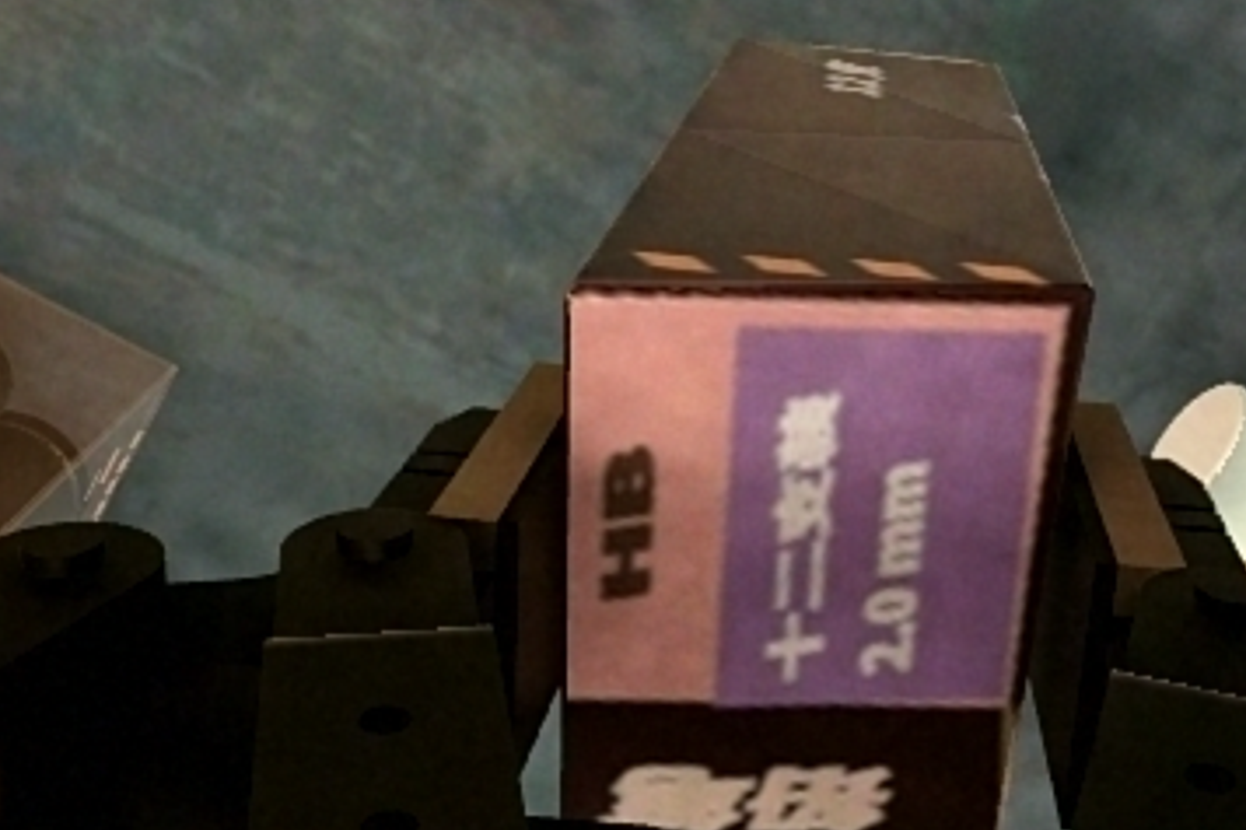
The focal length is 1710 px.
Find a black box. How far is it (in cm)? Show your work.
Position in the image: (894, 485)
Opposite edges: (564, 403), (1059, 489)
Size in pixels = sqrt((1059 - 564)^2 + (489 - 403)^2) = 502 px
Actual size: about 3.9 cm
Depth = focal length * actual size / size in pixels = 1710 * 3.9 / 502 = 13.3 cm
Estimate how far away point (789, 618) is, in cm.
13.8
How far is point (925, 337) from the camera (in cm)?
13.1
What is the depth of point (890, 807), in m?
0.143
